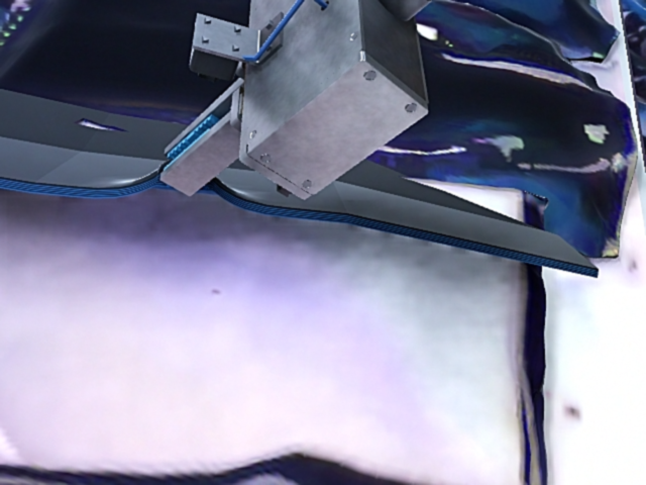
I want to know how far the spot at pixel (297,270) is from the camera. Around 22.5 inches.
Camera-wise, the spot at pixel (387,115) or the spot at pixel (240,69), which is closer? The spot at pixel (387,115) is nearer the lens.
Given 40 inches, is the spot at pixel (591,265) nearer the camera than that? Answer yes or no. Yes.
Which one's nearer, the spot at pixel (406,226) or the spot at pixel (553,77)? That would be the spot at pixel (406,226).
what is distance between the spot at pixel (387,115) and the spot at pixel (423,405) Around 10.3 inches.
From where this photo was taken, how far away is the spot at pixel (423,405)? Around 20.6 inches.
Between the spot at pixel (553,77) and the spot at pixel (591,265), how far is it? About 14.1 inches, straight-line.
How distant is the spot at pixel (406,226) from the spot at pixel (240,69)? About 6.3 inches apart.
